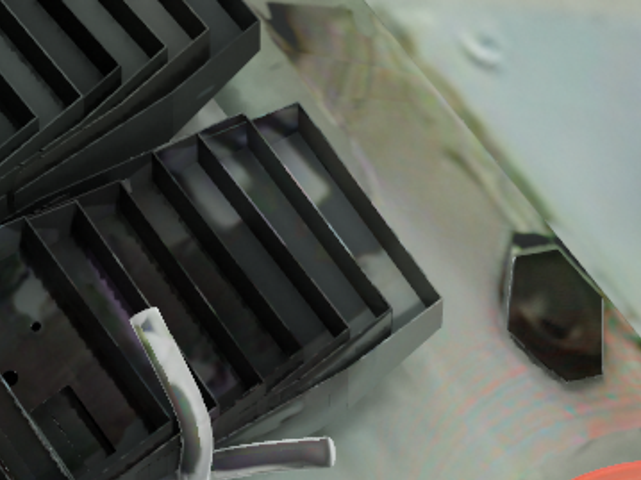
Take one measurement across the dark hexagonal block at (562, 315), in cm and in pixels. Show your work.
Physical size ≈ 5.1 cm
Edges: (507, 315), (603, 315)
Size in the image = 603 − 507 = 96 px
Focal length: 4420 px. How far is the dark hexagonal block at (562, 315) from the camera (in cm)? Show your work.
Distance from the camera = focal length × physical size ÷ size in the image = 4420 × 5.1 ÷ 96 = 234.8 cm
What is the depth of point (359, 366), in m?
2.156
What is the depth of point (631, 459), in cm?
223.8
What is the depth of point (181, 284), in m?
2.167
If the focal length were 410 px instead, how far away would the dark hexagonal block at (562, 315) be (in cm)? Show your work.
Distance from the camera = focal length × physical size ÷ size in the image = 410 × 5.1 ÷ 96 = 21.8 cm
